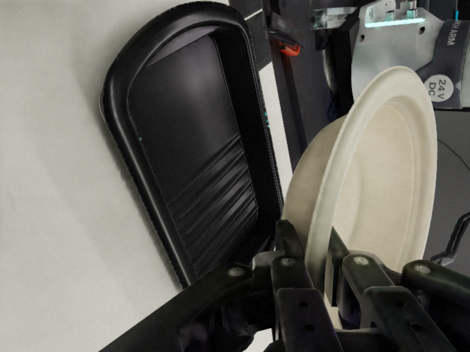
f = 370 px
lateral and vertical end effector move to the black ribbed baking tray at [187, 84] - left by 2.7 inches / up by 2.5 inches
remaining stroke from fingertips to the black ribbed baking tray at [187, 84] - 5.4 inches
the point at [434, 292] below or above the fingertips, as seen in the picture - below
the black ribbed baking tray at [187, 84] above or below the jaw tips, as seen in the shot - above
